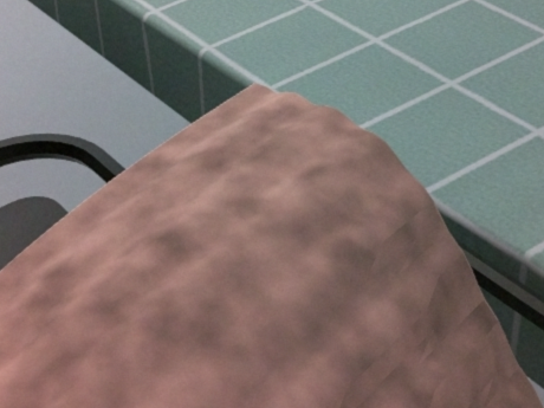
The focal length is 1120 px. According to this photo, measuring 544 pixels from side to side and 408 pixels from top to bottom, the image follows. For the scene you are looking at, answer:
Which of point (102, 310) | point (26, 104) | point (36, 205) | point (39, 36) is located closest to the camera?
point (102, 310)

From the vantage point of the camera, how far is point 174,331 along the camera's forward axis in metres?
0.17

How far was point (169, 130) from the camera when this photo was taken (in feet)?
1.23

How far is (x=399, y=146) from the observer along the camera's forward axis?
13.84 inches

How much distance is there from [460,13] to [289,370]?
267 millimetres

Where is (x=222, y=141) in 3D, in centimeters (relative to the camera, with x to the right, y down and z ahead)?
(-1.0, -1.2, 21.9)

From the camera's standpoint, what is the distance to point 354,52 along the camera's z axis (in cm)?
39.8

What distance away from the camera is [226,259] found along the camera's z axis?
0.19 meters

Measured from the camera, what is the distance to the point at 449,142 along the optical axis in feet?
1.15

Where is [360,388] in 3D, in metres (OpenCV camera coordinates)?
(0.014, 0.029, 0.178)

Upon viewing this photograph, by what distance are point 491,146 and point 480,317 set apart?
0.15 metres

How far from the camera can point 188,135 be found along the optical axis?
227 millimetres

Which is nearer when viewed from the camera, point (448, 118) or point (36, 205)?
point (36, 205)

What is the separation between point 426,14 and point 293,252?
0.804 ft

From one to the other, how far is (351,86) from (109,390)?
0.23 m

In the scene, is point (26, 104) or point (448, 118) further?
point (26, 104)

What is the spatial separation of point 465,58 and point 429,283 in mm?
205

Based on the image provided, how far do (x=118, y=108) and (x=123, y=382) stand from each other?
23.1cm

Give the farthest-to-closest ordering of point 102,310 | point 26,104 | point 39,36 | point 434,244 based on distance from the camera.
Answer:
point 39,36, point 26,104, point 434,244, point 102,310

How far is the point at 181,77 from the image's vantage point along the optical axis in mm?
428

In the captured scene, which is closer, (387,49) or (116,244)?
(116,244)

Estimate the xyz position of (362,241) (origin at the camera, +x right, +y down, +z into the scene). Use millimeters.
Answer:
(16, 7, 194)

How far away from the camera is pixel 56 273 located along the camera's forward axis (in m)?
0.19
